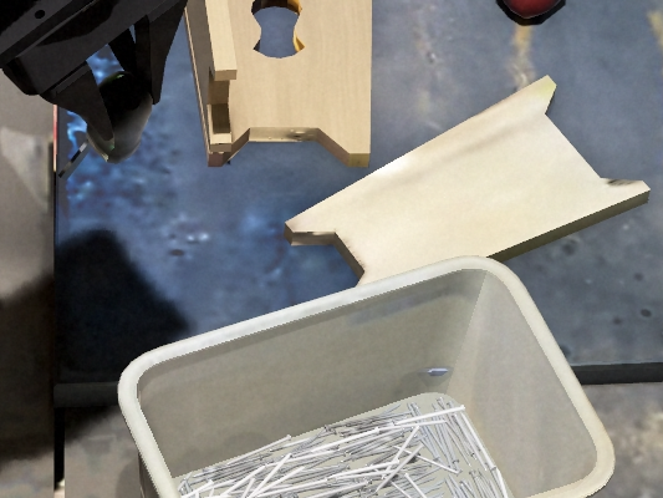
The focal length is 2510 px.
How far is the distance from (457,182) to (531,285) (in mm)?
61

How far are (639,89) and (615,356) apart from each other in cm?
16.3

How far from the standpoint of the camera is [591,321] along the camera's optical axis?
1124 millimetres

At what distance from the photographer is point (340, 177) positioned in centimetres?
116.5

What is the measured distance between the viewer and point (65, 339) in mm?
1095

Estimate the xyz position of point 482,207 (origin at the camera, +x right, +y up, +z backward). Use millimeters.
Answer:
(69, 19, -1148)

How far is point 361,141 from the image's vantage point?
1.167 meters

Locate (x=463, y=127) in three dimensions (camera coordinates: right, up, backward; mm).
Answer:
(62, 57, -1177)

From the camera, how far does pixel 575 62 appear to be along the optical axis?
1.222m

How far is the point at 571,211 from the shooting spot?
1.151 m

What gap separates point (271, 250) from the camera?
1.135 m

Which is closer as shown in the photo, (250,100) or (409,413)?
(409,413)

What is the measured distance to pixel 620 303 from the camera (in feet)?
3.715

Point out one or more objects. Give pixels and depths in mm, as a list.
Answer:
- pale wooden side panel (486, 162): 1165 mm
- plastic nail tub (526, 389): 1059 mm
- tan keyhole panel (234, 65): 1113 mm

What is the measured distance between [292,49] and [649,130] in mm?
176

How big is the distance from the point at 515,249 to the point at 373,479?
0.436 ft
